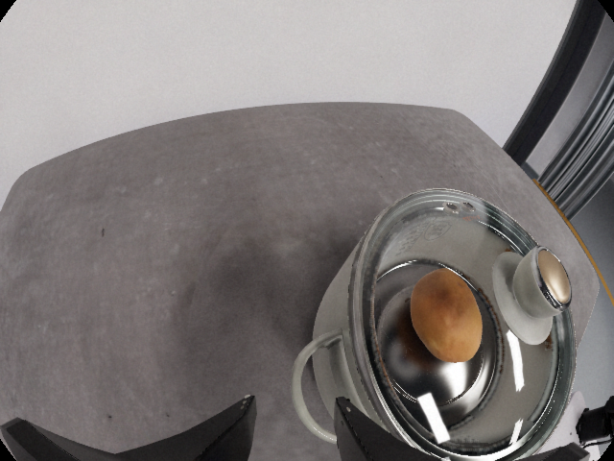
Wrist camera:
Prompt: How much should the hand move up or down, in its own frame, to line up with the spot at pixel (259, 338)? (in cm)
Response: 3.1 cm down

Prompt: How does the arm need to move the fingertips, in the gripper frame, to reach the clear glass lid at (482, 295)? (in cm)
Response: 10.7 cm to the right; 3.4 cm up; 3.7 cm forward

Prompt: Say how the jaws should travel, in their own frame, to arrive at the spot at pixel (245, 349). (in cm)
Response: 5.8 cm to the left; 4.1 cm down; 15.5 cm forward

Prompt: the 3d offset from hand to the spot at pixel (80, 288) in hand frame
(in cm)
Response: 28.6 cm to the left; 0.5 cm up; 14.8 cm forward

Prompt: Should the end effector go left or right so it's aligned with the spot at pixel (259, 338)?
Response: left

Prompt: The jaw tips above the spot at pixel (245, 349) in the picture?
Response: no

